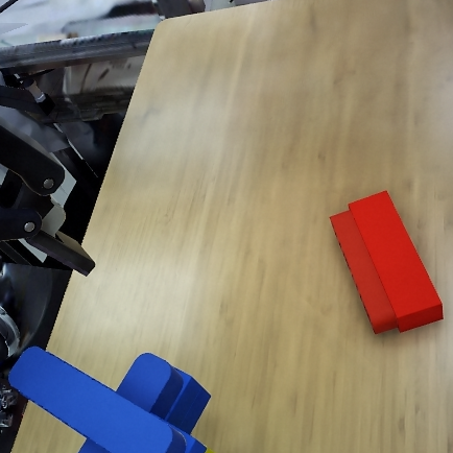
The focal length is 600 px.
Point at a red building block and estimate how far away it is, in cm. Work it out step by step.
Position in the image: (394, 264)
Edge pixels: (360, 199), (412, 328)
Apparent span = √((412 − 360)² + (328 − 199)²) = 139 px
Real span ≈ 13.0 cm
Distance from the camera = focal length × real span / apparent span = 600 × 13.0 / 139 = 56.1 cm
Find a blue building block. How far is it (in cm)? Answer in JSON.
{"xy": [159, 447], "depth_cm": 31.6}
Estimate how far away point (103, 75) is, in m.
1.322
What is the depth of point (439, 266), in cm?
54.3
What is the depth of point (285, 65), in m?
0.762
